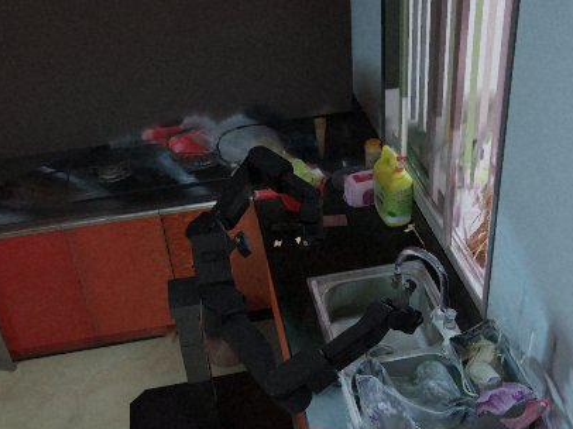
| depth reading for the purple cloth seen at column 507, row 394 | 6.2 feet |
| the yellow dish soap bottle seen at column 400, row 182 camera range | 8.9 feet |
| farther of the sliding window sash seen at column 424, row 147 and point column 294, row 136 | Point column 294, row 136 |
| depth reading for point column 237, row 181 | 8.5 feet |
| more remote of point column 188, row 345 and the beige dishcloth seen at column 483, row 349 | Point column 188, row 345 |
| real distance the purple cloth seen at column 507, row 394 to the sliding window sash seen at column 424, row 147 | 3.3 feet |
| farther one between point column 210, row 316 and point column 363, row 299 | Point column 363, row 299 |
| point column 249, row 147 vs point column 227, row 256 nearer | Point column 227, row 256 |
